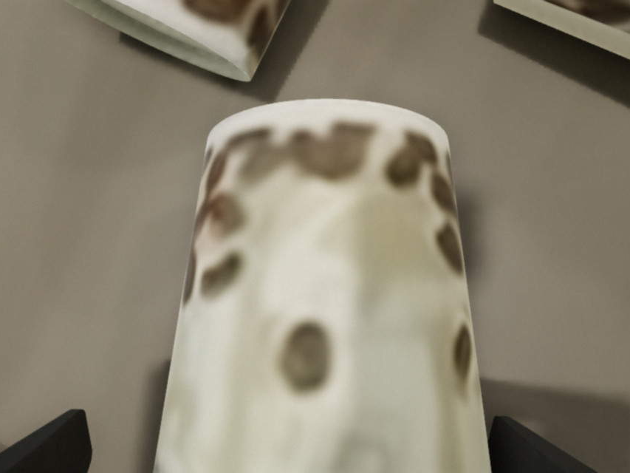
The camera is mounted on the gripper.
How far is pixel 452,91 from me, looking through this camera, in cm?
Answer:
13.5 cm
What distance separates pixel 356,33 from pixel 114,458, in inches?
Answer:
6.0 in
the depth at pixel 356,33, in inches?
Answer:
5.4 in
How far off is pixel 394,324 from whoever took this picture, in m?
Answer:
0.074 m
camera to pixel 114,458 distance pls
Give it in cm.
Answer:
14.1 cm
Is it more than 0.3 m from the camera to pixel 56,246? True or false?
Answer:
False
